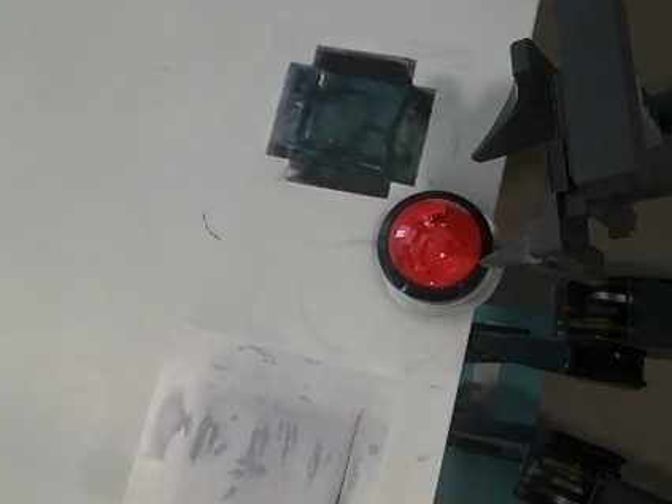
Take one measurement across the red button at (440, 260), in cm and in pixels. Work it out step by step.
Physical size ≈ 11.4 cm
Opposite edges: (440, 191), (440, 317)
Size in the image = 317 - 191 = 126 px
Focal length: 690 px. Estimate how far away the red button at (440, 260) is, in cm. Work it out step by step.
Distance from the camera = focal length · physical size / size in the image = 690 · 11.4 / 126 = 62.4 cm
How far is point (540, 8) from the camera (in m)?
1.49
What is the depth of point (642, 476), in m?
1.24
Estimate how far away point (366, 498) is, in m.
0.60
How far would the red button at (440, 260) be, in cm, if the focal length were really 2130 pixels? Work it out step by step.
Distance from the camera = focal length · physical size / size in the image = 2130 · 11.4 / 126 = 192.7 cm
